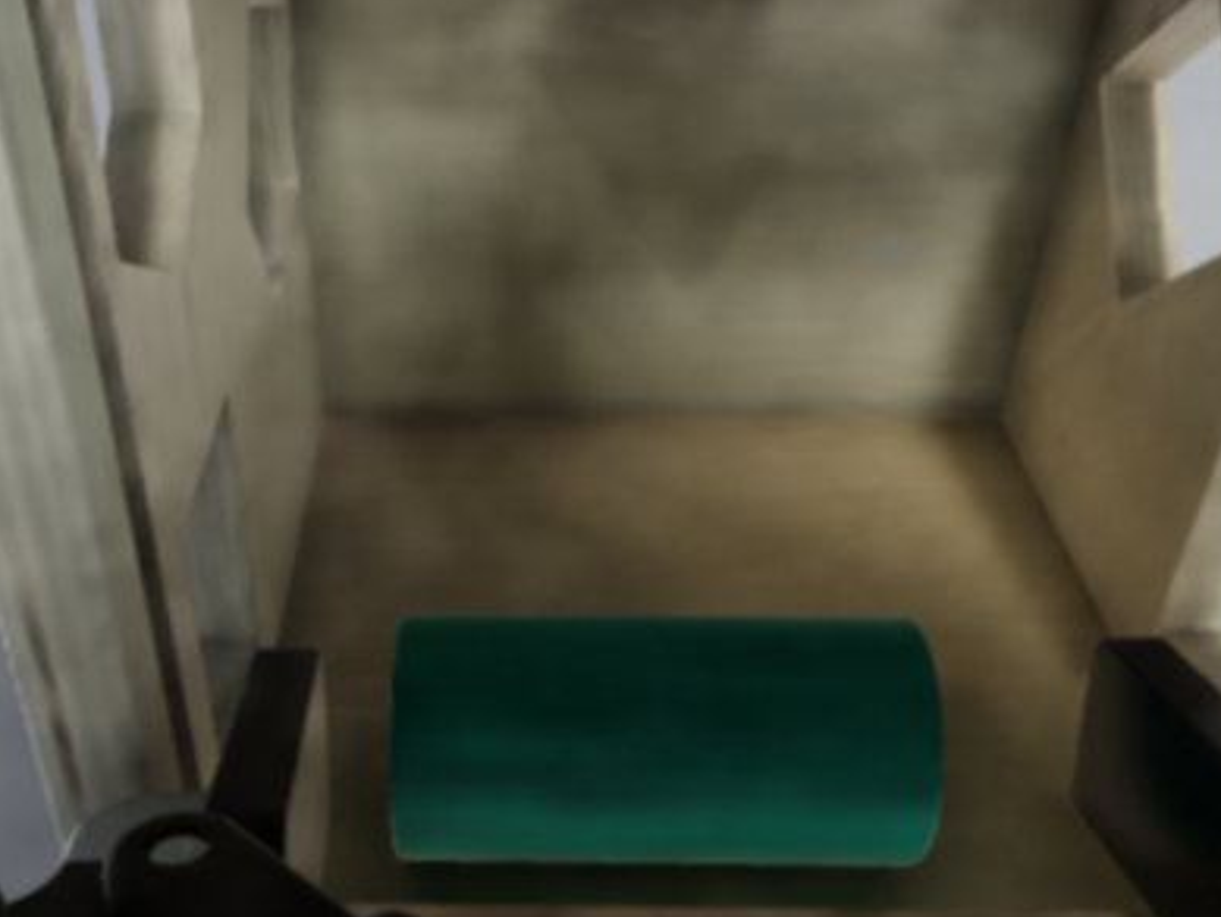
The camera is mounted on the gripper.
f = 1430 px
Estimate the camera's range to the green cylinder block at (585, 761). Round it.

Roughly 16 centimetres.

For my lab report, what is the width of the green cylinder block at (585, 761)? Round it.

Roughly 3 centimetres.

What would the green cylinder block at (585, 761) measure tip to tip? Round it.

Roughly 6 centimetres.

